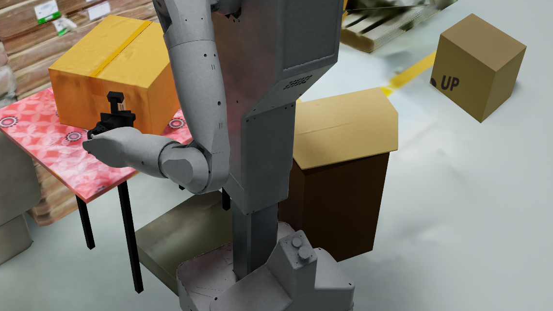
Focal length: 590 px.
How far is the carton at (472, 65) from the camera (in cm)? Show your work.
Physical span ≈ 53.3 cm
Endpoints: (438, 44), (512, 90)
Span in pixels = √((512 - 438)² + (90 - 44)²) = 87 px
Depth = focal length × physical span / span in pixels = 590 × 53.3 / 87 = 361.5 cm
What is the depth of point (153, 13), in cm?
264.5
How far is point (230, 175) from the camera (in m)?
1.880
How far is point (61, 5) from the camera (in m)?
2.258
